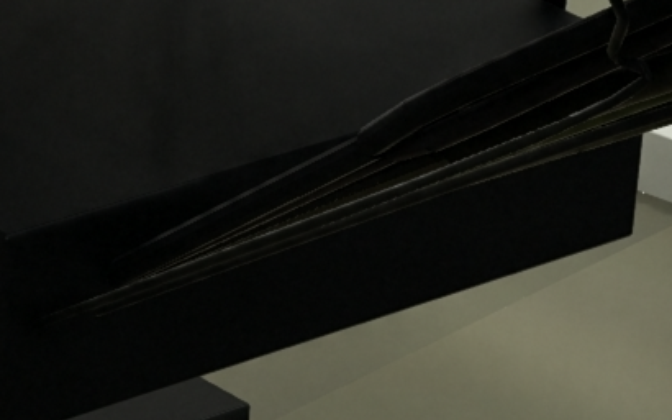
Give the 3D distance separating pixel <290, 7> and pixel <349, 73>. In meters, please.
around 0.09 m
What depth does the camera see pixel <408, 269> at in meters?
around 2.53 m
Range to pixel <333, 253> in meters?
around 2.48 m
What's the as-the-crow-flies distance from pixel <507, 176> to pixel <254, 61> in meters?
around 0.14 m
